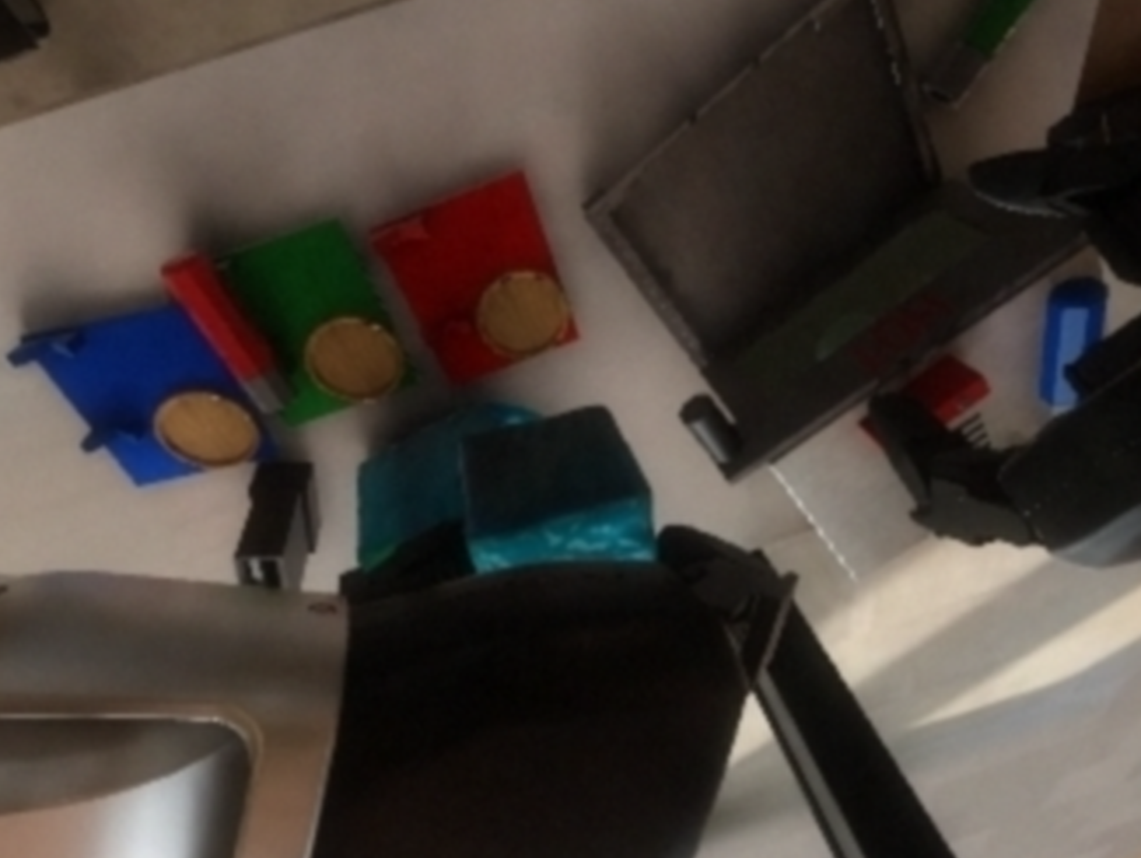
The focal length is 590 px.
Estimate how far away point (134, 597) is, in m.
0.090
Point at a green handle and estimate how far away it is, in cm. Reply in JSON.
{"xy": [950, 75], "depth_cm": 28.4}
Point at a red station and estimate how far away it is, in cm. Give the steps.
Pixel: (495, 271)
Endpoints: (443, 200), (507, 367)
Span in the image = sqrt((507 - 443)**2 + (367 - 200)**2) = 179 px
Actual span ~ 9.1 cm
Distance from the camera = focal length * actual span / span in the image = 590 * 9.1 / 179 = 30.0 cm
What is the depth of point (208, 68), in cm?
23.8
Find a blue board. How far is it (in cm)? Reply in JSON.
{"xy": [155, 379], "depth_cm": 30.1}
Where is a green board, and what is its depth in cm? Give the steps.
Pixel: (334, 362)
Endpoints: (280, 235), (353, 405)
Span in the image = sqrt((353 - 280)**2 + (405 - 235)**2) = 185 px
Actual span ~ 9.0 cm
Distance from the camera = focal length * actual span / span in the image = 590 * 9.0 / 185 = 28.7 cm
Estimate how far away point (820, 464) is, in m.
0.283
